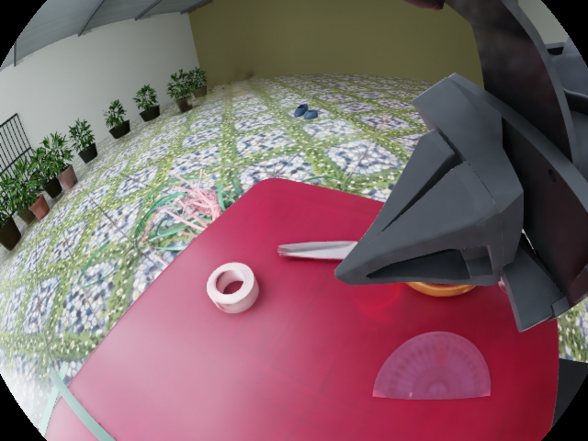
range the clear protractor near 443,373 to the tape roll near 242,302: 17 cm.
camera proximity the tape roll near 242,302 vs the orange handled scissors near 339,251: The tape roll.
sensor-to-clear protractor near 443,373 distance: 12 cm.
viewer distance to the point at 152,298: 20 cm.
